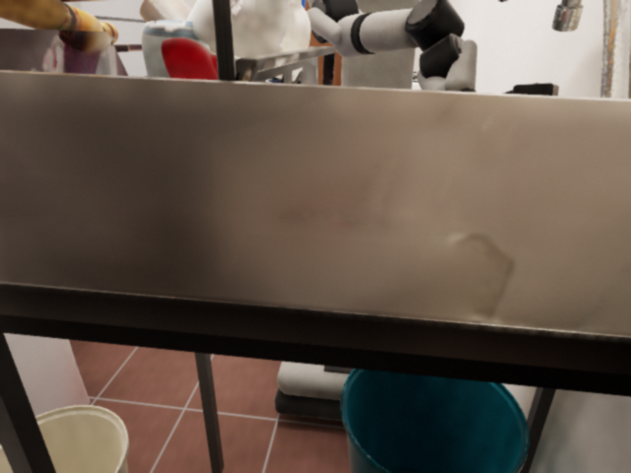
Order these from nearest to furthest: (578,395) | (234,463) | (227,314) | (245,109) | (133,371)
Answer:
1. (245,109)
2. (227,314)
3. (578,395)
4. (234,463)
5. (133,371)

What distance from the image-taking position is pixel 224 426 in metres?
1.276

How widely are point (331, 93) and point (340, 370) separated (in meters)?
1.084

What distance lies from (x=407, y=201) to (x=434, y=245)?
3.6 cm

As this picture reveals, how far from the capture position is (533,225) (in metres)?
0.264

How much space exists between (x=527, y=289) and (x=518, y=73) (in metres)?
1.202

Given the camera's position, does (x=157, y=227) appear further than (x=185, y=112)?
Yes

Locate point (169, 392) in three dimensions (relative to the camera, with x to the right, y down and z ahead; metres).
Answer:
(-0.485, 0.517, 1.396)

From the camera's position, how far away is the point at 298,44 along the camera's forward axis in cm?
51.7

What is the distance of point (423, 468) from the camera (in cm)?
113.3

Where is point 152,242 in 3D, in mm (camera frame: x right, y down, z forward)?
(-119, 5, 308)

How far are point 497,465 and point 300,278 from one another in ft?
2.845

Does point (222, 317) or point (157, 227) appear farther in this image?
point (222, 317)

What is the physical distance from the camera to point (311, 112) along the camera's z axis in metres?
0.254

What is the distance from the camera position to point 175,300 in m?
0.327

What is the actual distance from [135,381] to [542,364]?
143.3 cm

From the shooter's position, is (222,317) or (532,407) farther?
(532,407)

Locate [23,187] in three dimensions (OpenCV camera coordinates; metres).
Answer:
(-0.210, -0.035, 0.303)

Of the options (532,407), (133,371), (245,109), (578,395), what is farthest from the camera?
(133,371)

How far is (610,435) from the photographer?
2.272 feet

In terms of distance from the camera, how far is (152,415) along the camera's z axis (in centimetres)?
131.1

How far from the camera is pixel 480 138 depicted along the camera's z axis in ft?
0.809

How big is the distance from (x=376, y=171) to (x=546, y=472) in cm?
95.3
